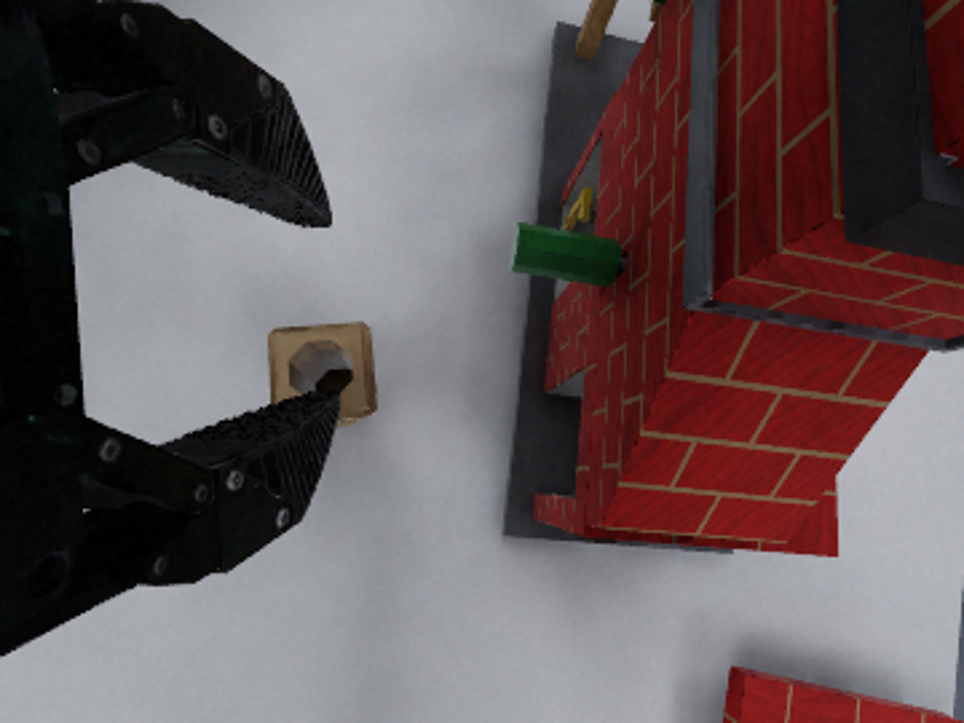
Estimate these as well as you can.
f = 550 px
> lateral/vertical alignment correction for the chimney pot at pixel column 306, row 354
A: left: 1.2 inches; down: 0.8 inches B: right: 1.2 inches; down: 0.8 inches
A
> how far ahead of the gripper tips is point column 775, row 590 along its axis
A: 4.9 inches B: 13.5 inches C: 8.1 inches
A
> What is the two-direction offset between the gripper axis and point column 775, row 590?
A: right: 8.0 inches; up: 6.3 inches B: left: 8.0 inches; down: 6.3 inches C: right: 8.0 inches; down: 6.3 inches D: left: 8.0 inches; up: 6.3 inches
C
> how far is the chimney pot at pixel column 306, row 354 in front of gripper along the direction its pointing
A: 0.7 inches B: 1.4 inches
B
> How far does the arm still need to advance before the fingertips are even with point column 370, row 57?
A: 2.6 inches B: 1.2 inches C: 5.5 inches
C
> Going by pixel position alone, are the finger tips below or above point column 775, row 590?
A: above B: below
A
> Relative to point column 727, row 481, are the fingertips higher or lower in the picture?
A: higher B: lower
A
